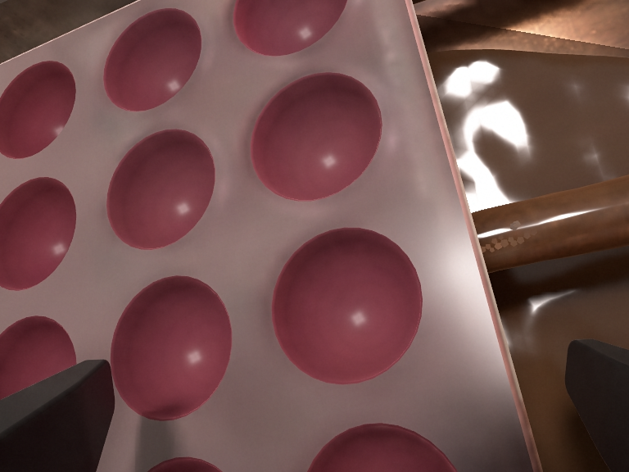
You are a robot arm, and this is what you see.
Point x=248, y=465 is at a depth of 4.2 in.
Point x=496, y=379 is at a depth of 3.8 in.
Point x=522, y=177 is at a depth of 6.5 in.
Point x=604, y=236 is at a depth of 4.8 in.
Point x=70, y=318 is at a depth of 5.2 in.
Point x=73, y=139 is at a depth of 5.9 in.
